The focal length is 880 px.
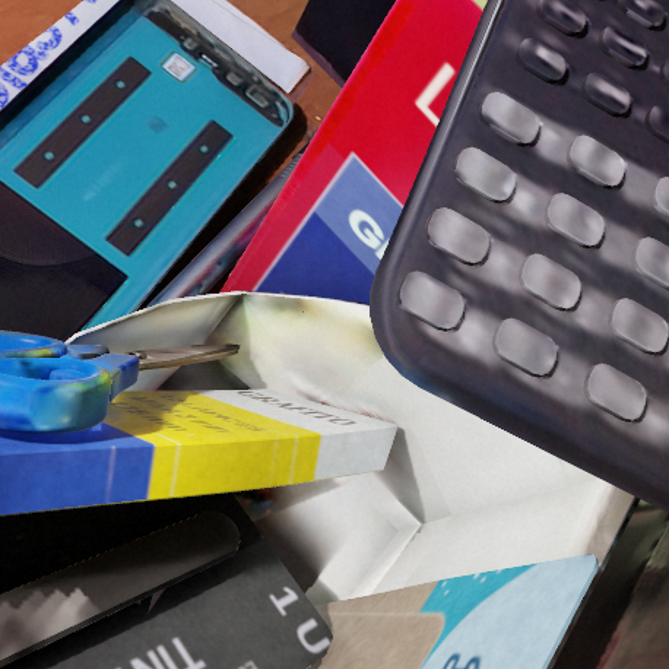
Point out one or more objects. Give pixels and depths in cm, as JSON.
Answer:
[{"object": "blue scissors", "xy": [0, 379], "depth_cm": 17.3}]

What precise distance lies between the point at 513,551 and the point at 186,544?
0.262 ft

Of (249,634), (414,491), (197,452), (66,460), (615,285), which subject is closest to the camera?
(615,285)

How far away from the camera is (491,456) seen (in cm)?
22.6

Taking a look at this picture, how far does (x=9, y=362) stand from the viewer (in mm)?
188

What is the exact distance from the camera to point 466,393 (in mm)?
116

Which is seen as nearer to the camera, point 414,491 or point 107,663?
point 107,663

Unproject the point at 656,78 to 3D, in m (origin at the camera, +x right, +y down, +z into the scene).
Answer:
(0.050, -0.040, 0.136)

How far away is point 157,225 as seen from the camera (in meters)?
0.306

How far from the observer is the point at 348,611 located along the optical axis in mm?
243

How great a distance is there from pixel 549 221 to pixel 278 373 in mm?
166

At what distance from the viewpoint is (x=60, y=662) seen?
189 millimetres

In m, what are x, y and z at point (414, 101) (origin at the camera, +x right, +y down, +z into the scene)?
(0.016, -0.046, 0.173)

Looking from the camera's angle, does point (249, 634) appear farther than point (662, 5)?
Yes

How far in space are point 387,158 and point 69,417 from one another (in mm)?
85

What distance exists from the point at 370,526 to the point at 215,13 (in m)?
0.204

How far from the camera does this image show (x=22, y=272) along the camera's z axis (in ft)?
0.934

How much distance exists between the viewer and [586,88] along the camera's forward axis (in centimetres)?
13.1
